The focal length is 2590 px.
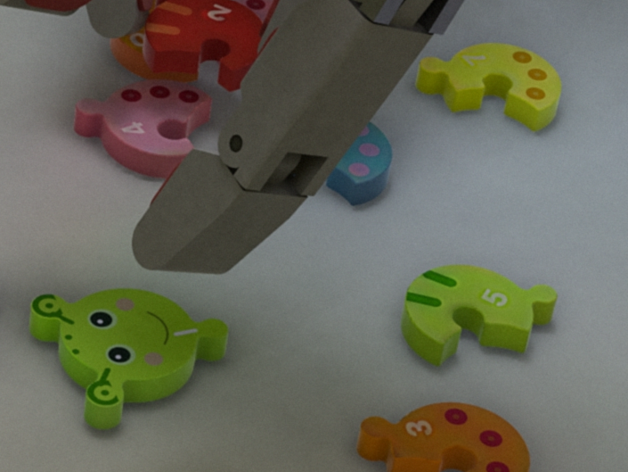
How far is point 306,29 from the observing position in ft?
2.75

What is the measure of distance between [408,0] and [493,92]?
0.31 metres

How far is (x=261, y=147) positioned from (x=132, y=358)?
0.477 ft

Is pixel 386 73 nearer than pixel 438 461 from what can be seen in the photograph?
Yes

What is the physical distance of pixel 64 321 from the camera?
971mm

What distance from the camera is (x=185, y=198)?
86.8 cm

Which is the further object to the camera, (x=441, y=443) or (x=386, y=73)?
(x=441, y=443)

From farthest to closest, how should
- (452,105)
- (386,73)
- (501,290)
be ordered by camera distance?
(452,105)
(501,290)
(386,73)

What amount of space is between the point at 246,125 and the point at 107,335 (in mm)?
149

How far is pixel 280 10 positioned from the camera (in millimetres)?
1038

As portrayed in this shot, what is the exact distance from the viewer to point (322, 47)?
0.83 m

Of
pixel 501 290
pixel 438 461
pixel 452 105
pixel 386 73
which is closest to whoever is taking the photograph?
pixel 386 73

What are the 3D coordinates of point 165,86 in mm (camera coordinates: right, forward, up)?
(-62, 1089, 63)

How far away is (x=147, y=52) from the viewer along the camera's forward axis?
3.495 feet

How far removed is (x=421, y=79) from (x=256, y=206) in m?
0.28

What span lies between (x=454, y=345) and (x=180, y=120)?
0.16m

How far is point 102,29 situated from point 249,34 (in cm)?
6.4

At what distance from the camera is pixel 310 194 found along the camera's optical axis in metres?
0.88

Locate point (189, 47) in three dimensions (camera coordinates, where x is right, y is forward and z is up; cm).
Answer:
(-5.1, 106.1, 7.7)

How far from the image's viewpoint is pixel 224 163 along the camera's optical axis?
85.8 cm

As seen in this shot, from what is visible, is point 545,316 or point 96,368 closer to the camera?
point 96,368

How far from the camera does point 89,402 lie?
943mm

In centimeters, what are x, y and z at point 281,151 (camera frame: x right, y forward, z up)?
(-1.0, 84.7, 2.8)
